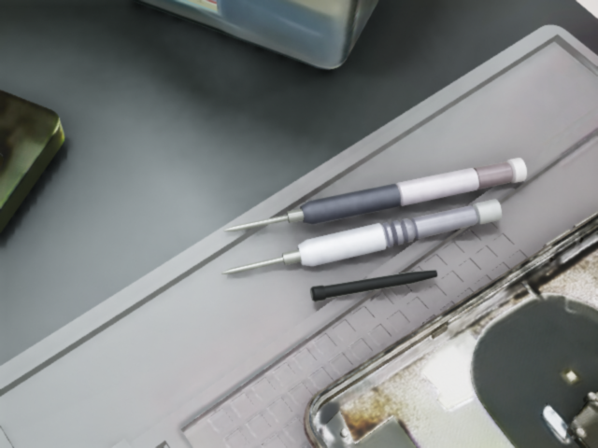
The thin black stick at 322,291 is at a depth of 23.6 cm.
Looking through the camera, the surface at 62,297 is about 24.5 cm away.
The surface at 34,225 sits 25.7 cm from the camera.
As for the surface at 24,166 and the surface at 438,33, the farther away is the surface at 438,33.
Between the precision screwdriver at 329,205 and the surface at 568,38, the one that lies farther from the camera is the surface at 568,38.
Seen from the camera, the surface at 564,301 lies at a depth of 24.5 cm.
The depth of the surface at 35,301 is 24.4 cm.
